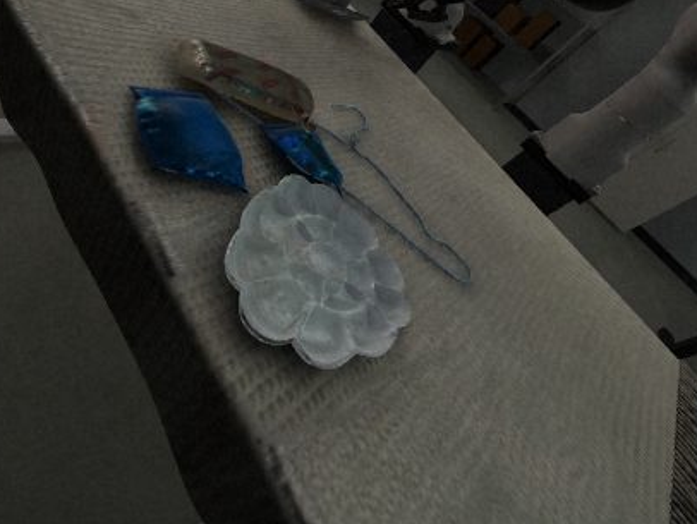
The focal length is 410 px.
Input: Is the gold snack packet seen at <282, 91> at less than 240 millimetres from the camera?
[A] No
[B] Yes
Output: A
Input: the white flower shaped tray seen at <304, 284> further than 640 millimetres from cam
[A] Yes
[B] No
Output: B
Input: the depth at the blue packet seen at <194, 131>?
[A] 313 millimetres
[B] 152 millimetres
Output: A
